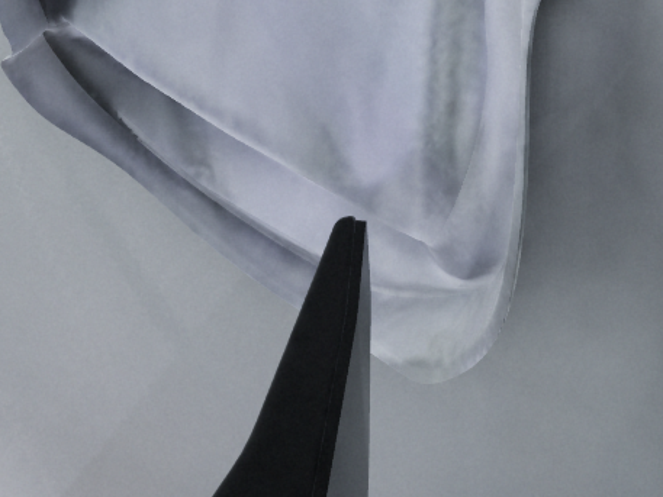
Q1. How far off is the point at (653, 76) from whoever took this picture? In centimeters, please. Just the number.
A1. 11

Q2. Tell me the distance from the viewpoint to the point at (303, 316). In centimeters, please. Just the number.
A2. 9

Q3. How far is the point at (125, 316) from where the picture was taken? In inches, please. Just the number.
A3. 9

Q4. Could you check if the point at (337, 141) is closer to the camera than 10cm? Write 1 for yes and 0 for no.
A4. 0

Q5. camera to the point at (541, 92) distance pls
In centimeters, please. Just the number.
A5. 12

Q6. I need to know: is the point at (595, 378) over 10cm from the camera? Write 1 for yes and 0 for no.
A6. 1

